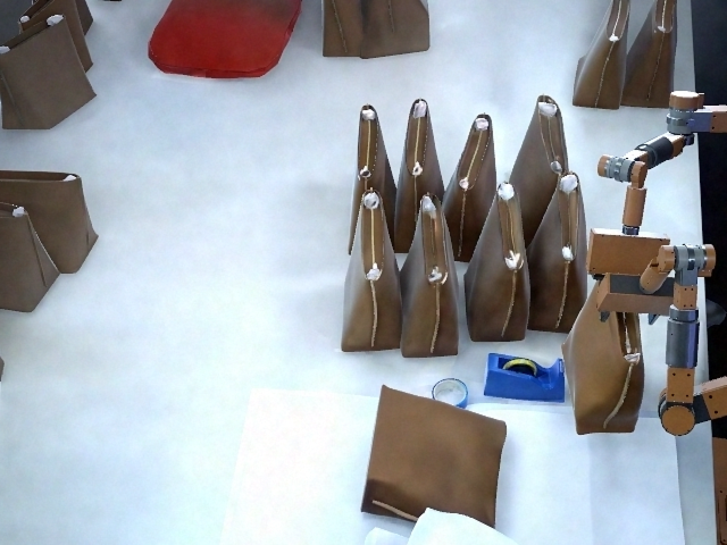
The extra depth of the point at (156, 202) over the point at (652, 249) is 1.0 m.
Comparing the brown leather handbag at pixel (612, 374) and the point at (485, 39), the smaller distance from the camera belongs to the brown leather handbag at pixel (612, 374).
Seen from the camera, the point at (337, 346) lies at a depth of 2.8 m.
Along the camera's viewing axis, the point at (541, 436) is 2.5 m out.
In this image, the depth of the point at (619, 470) is roughly 2.5 m.
The estimated depth of the point at (161, 523) from the camera is 2.4 m.
